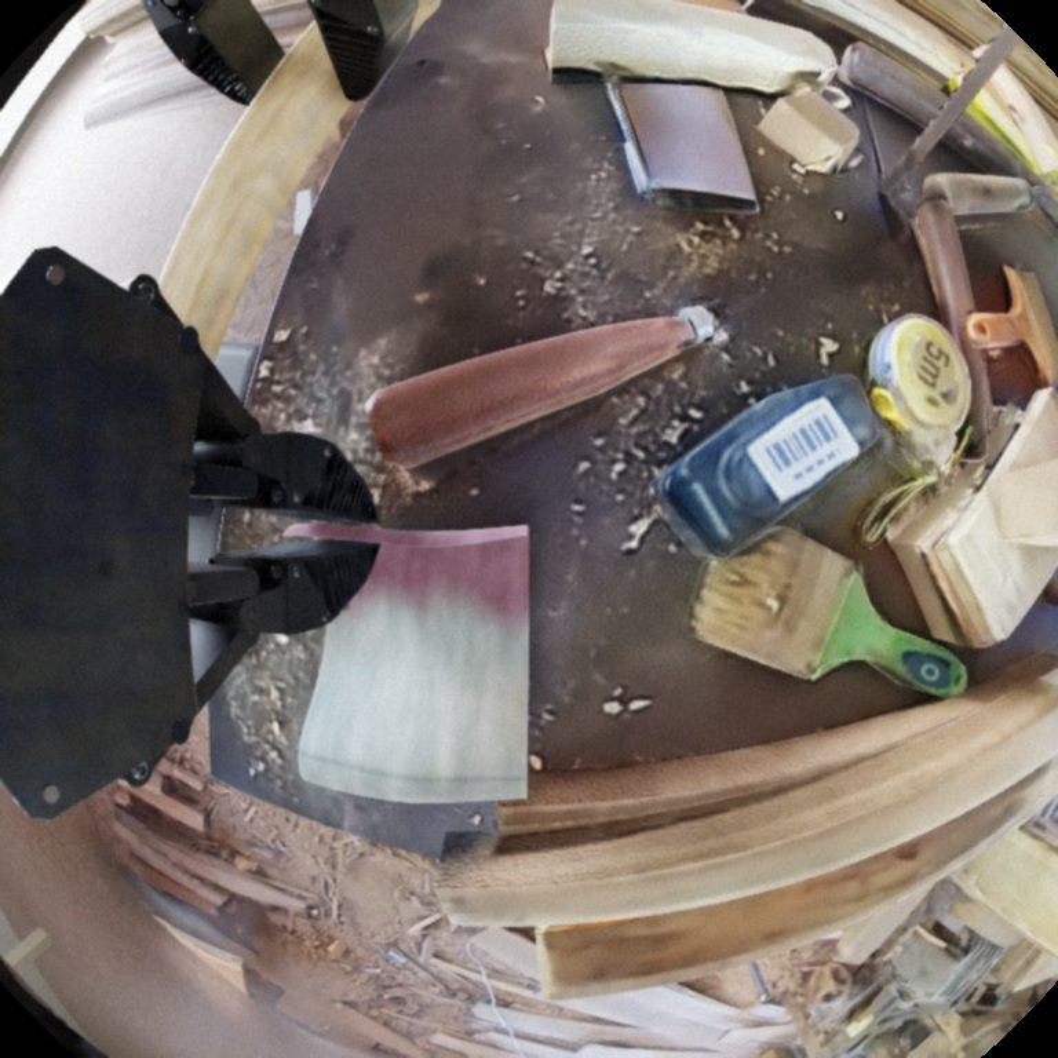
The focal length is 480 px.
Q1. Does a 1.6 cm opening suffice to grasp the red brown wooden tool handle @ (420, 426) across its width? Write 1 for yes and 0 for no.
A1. 0

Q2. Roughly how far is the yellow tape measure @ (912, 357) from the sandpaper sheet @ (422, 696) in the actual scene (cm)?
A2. approx. 27.5 cm

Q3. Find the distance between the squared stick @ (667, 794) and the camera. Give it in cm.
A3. approx. 17.5 cm

